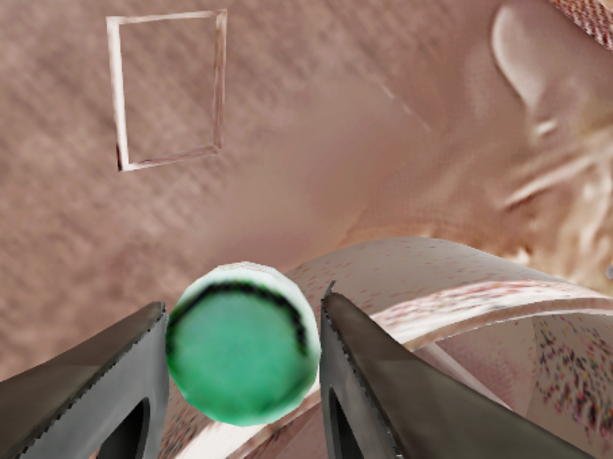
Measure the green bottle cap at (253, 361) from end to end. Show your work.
Actual size ≈ 2.9 cm
Opposite edges: (200, 277), (286, 413)
Size in pixels = √((286 - 200)² + (413 - 277)²) = 161 px
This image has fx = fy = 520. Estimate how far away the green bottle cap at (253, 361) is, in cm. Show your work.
Distance = focal length × actual size / size in pixels = 520 × 2.9 / 161 = 9.4 cm
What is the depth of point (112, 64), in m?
0.159
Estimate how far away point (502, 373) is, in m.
0.207
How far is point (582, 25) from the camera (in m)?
0.186
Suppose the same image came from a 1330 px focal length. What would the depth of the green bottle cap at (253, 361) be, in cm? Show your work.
Distance = focal length × actual size / size in pixels = 1330 × 2.9 / 161 = 24.0 cm
